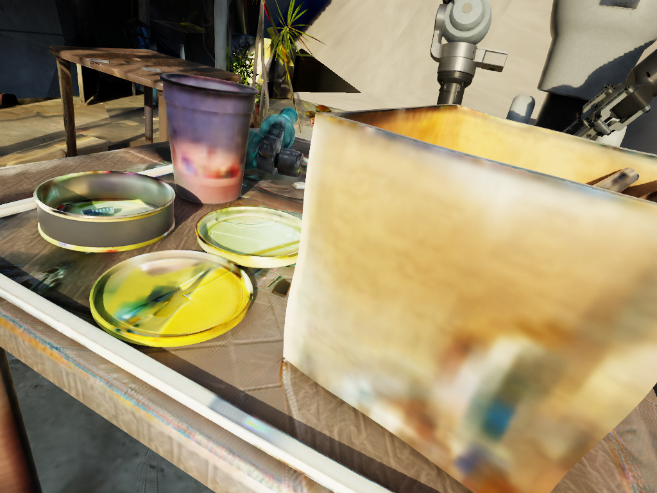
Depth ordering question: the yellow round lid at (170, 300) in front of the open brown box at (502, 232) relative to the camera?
no
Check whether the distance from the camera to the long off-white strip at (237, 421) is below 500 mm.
yes
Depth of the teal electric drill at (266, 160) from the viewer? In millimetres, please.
634 mm
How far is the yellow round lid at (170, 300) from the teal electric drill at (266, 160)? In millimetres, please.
358 mm
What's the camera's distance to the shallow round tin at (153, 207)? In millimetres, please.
482 mm
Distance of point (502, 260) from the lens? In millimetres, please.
169 mm
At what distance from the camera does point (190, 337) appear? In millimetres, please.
288 mm
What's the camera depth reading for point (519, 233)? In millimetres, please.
159 mm
